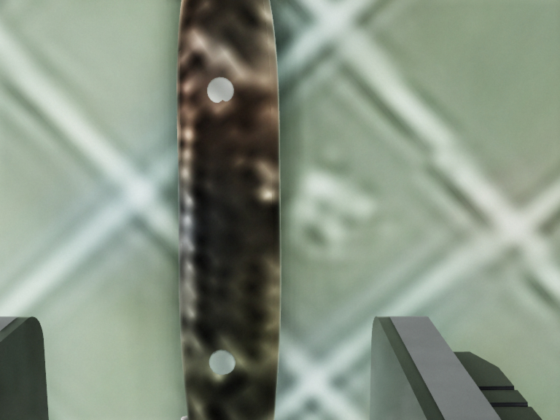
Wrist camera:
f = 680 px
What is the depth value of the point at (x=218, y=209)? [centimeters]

approx. 11 cm

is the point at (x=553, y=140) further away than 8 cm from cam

yes

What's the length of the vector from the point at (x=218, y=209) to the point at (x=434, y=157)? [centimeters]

approx. 4 cm

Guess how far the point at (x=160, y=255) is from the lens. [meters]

approx. 0.13 m

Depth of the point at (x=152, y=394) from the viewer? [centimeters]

approx. 13 cm

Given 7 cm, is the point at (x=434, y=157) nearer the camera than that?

no

